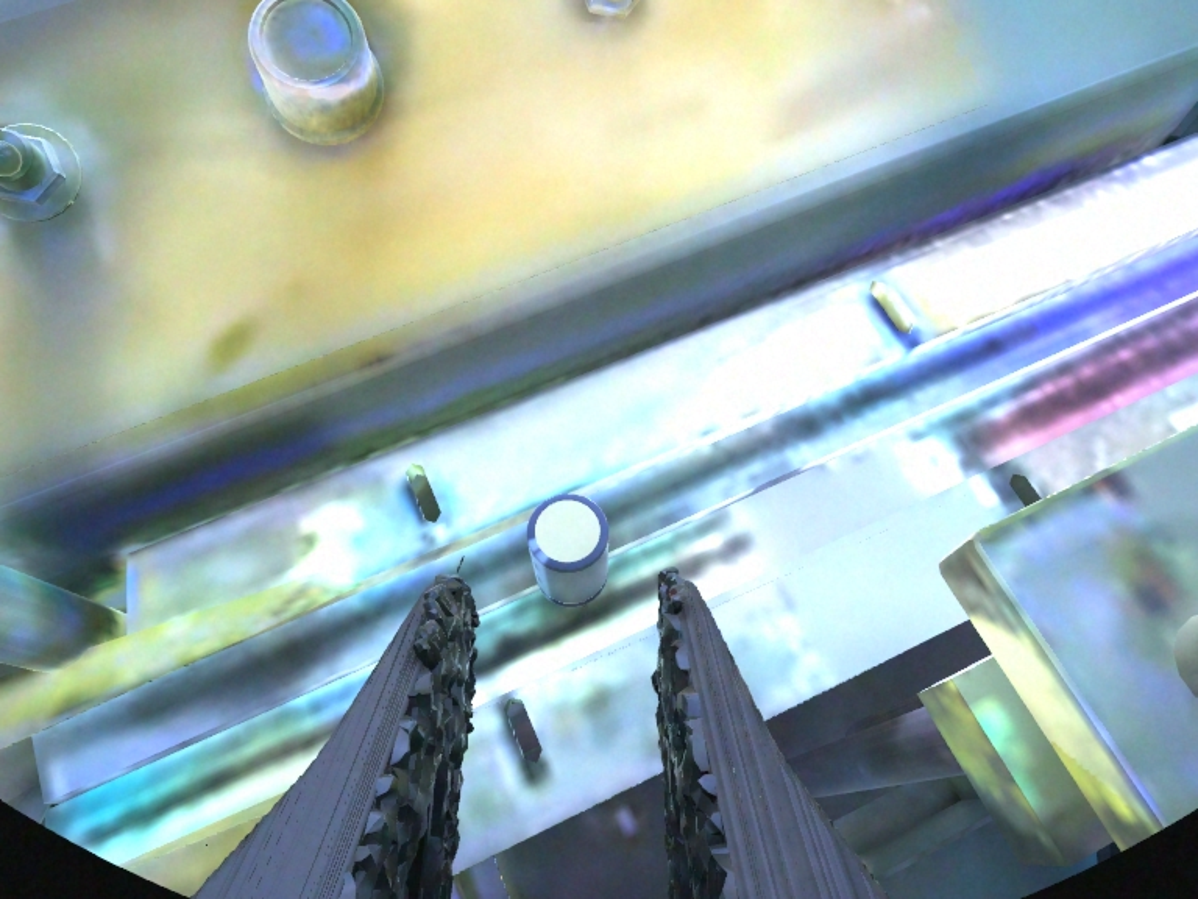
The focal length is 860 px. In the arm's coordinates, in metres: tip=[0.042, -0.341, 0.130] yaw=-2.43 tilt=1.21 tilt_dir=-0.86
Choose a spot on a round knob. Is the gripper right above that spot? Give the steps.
Round knob: at (301, 49)
Spot straight below the gripper: (571, 656)
Error right in the image: about -0.045 m
Error up in the image: about 0.090 m
Image right, in the arm's axes = (cos(yaw), sin(yaw)) = (cos(-2.43), sin(-2.43)) = (-0.757, -0.653)
Image up, in the arm's axes = (-sin(yaw), cos(yaw)) = (0.653, -0.757)
Move = error right * image right + error up * image up = -0.045 * (-0.757, -0.653) + 0.090 * (0.653, -0.757) = (0.093, -0.039) m
New position = tip + move = (0.042, -0.341) + (0.093, -0.039) = (0.135, -0.380) m
Length of the move = sqrt(0.093^2 + (-0.039)^2) = 0.101 m
Lined up (within 0.02 m)? 0.101 >= 0.02, so no
